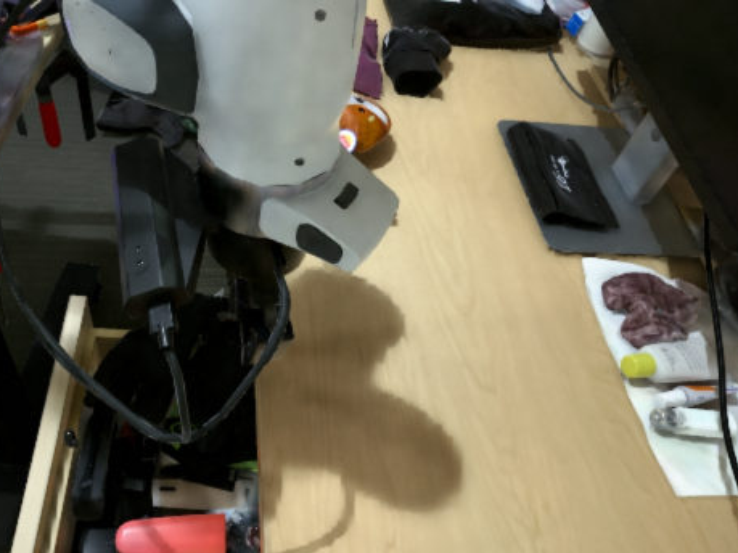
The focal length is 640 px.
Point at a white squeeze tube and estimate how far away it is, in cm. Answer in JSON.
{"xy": [700, 354], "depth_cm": 67.5}
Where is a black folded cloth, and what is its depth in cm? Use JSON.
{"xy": [417, 71], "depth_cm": 91.7}
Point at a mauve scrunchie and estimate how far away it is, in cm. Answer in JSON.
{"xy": [643, 285], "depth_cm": 71.5}
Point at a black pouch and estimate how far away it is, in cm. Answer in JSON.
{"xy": [542, 169], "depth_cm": 80.6}
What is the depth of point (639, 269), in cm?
75.1
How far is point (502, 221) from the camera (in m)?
0.782
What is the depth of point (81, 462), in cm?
66.4
